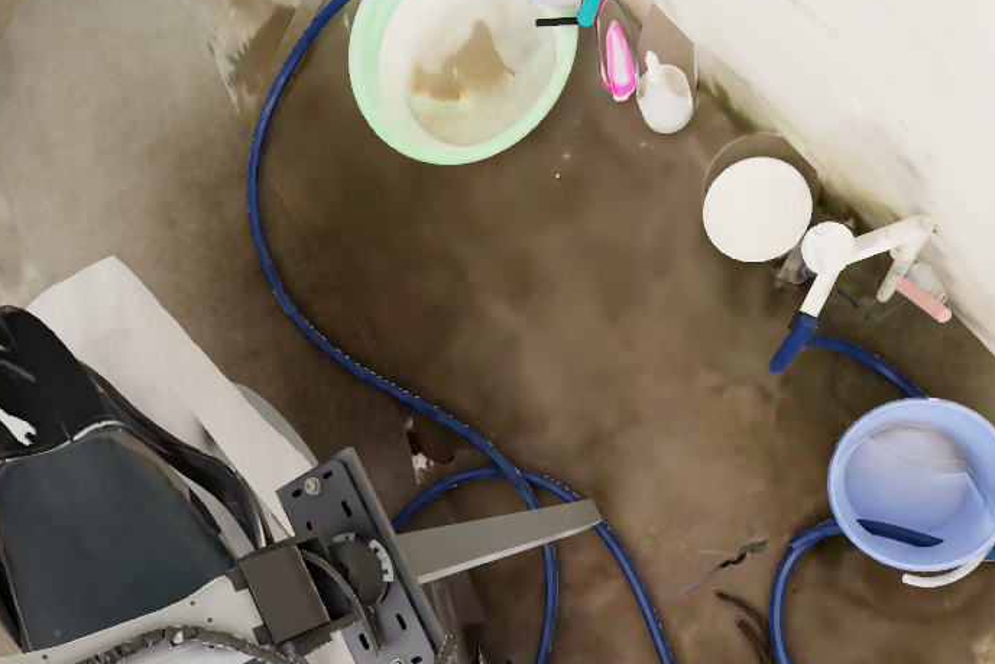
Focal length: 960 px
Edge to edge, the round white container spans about 0.2 m.
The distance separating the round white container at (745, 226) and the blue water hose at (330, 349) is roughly 0.8 m.
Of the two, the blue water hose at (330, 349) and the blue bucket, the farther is the blue water hose.
